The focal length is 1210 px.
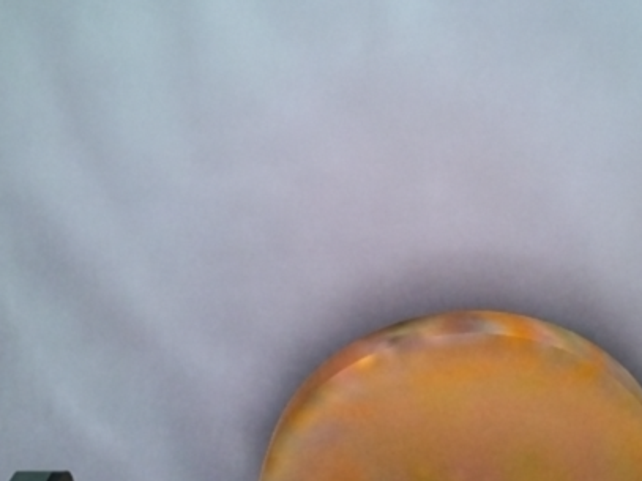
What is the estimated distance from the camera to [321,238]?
0.245 metres

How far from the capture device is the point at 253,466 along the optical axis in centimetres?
26.3

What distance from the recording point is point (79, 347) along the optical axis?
0.839 ft

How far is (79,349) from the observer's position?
256 millimetres

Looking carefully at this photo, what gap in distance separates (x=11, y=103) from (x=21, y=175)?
0.015 meters

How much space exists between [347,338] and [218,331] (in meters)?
0.027

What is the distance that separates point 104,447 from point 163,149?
6.6cm

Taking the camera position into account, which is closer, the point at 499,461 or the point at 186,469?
the point at 499,461

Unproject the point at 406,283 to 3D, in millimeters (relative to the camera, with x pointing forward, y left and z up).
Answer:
(247, -17, -9)

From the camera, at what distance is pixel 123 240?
0.249m

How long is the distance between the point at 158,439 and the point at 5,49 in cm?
8.6

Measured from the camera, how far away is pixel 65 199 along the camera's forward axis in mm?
247

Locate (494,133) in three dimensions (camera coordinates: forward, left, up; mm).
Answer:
(235, -34, 21)

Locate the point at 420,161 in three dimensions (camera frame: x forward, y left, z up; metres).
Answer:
(0.238, -0.020, 0.016)

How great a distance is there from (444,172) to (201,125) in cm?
4.9

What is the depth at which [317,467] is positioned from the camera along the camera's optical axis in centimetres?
24.6

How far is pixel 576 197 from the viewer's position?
0.238m

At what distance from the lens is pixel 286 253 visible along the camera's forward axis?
247 millimetres

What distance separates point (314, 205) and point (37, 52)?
6.1cm
